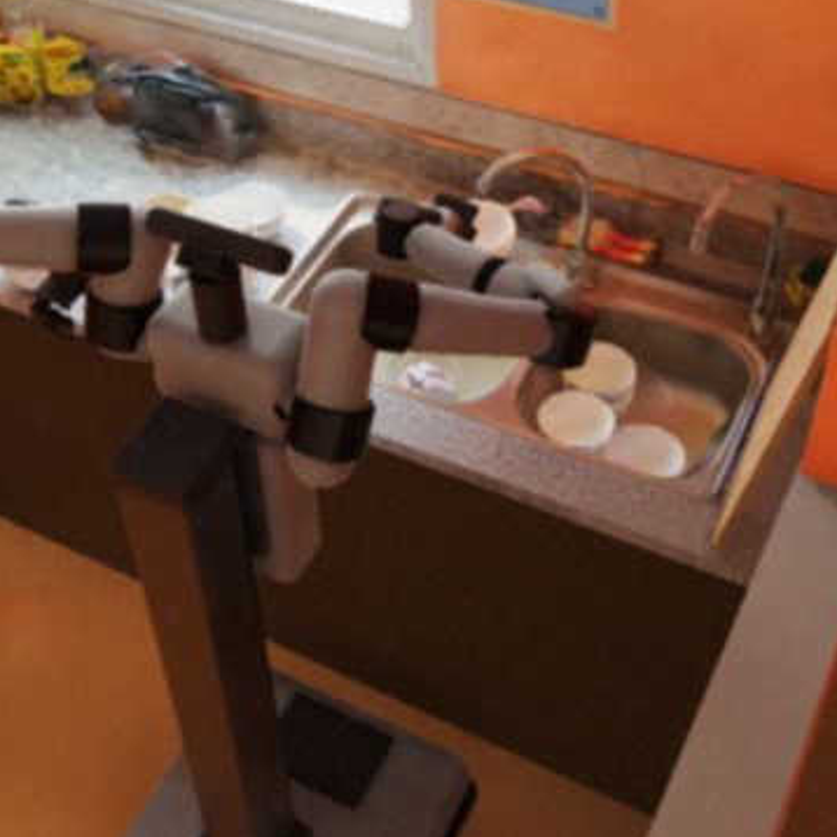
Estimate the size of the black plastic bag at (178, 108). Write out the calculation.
Real size ~ 41.5 cm
Edges: (70, 65), (261, 141)
Size in pixels = sqrt((261 - 70)**2 + (141 - 65)**2) = 206 px
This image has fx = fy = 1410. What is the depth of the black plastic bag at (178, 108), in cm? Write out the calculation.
Depth = focal length * real size / size in pixels = 1410 * 41.5 / 206 = 284.1 cm
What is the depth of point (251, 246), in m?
1.535
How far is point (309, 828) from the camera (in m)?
2.264
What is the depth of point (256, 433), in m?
1.691
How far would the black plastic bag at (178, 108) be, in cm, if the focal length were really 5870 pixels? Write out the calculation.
Depth = focal length * real size / size in pixels = 5870 * 41.5 / 206 = 1182.5 cm
